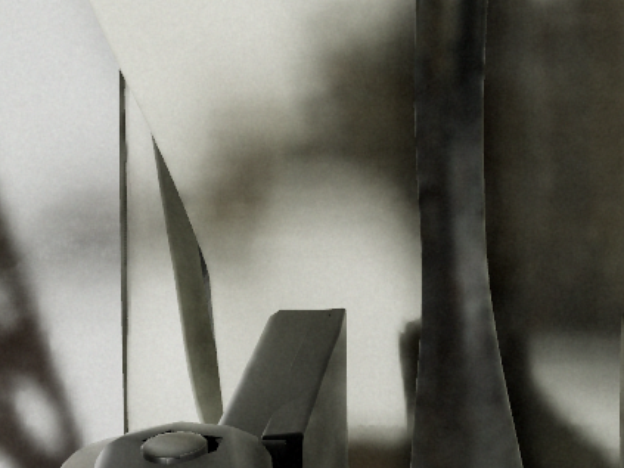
lens-to-surface at (55, 251) distance	21 cm
the surface at (201, 352) distance to camera	21 cm
the surface at (531, 296) range from camera	19 cm
sensor-to-surface at (314, 130) distance	19 cm
camera-to-surface at (220, 28) distance	18 cm
the surface at (531, 87) distance to camera	18 cm
